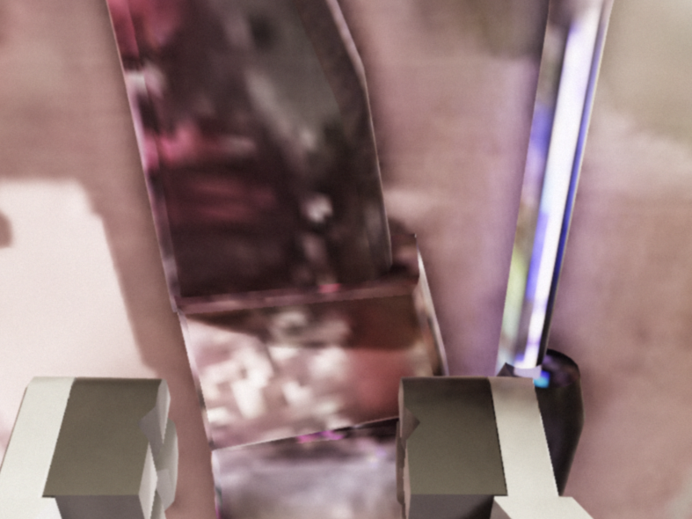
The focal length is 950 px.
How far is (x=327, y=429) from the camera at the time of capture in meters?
0.131

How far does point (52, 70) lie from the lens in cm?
11.3

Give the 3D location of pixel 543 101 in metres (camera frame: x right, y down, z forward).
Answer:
(0.023, -0.018, 0.108)

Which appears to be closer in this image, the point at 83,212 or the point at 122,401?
the point at 122,401

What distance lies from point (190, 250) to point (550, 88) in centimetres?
4.6

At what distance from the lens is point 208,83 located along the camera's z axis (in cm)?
10.2

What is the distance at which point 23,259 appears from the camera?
12.9 centimetres

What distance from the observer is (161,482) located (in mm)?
108

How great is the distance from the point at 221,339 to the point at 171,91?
0.112ft

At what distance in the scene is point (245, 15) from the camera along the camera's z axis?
0.097 meters

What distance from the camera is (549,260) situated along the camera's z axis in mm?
120

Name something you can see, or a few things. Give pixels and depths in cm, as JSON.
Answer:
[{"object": "screwdriver", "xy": [556, 392], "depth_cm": 12.8}]

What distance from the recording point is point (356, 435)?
0.135 metres

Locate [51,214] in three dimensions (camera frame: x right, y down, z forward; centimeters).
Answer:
(-3.9, -0.6, 12.5)

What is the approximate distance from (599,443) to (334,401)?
49mm

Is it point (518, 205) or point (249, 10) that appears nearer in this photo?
point (249, 10)

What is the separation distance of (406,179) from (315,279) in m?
0.018
